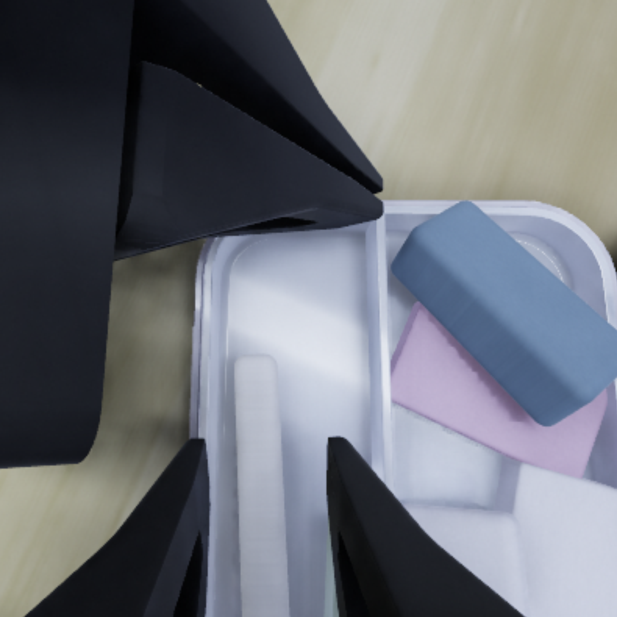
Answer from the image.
(1) The white eraser at (269, 527) and the blue eraser at (499, 305): distance?
Solution: 2.3in
(2) Ignore everything else; how wide is the blue eraser at (499, 305)?
Solution: 0.9in
(3) Compute the depth of the blue eraser at (499, 305) in camera coordinates.
Solution: 4.4in
